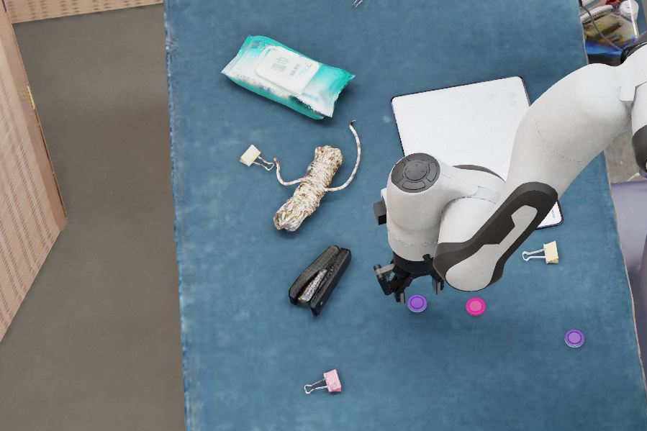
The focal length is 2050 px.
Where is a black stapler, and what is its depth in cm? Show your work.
Pixel: (324, 273)
Edge pixels: (303, 304), (337, 246)
Size in the image = √((337 − 303)² + (304 − 246)²) = 67 px
Physical size ≈ 11.3 cm
Distance from the camera = focal length × physical size ÷ size in the image = 2050 × 11.3 ÷ 67 = 345.7 cm
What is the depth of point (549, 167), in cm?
274.3
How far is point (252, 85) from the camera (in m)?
3.407
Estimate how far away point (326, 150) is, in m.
3.335
